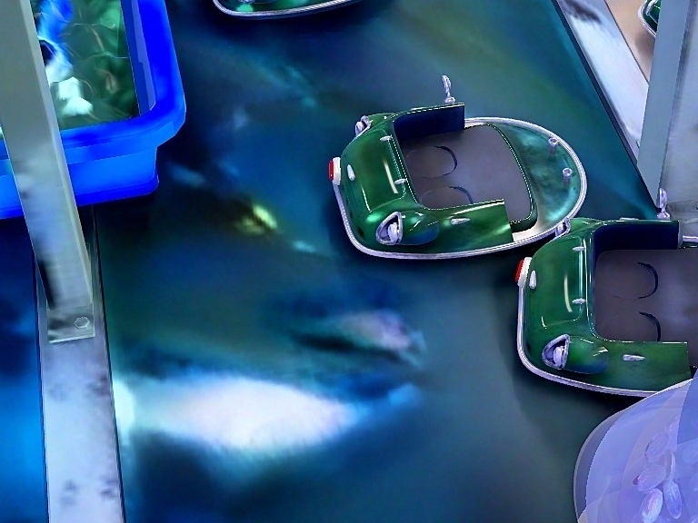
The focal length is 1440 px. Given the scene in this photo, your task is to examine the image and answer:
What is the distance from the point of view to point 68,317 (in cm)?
99.2

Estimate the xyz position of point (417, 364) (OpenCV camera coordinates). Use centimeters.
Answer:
(4.6, 6.9, 96.7)

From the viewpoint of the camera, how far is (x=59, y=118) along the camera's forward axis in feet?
3.474

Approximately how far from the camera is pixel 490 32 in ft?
4.006

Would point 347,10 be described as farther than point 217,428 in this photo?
Yes

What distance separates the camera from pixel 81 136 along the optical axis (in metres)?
1.002

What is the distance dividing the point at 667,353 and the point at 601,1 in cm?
44.1

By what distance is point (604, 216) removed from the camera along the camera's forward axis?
1.060 metres

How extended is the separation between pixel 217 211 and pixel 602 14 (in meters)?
0.384

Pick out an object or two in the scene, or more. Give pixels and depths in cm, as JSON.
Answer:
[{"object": "green toy vehicle", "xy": [438, 209], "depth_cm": 99.0}]

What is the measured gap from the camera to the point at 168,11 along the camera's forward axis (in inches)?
49.53

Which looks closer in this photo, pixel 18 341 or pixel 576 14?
pixel 18 341

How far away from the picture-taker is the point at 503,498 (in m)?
0.889

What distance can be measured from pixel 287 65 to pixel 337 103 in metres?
0.066

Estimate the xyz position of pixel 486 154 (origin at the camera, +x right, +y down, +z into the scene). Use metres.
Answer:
(0.102, -0.079, 1.064)

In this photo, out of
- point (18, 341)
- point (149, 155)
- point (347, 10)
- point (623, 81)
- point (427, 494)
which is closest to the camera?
point (427, 494)

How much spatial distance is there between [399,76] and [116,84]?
0.236 metres

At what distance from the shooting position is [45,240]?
0.950 m
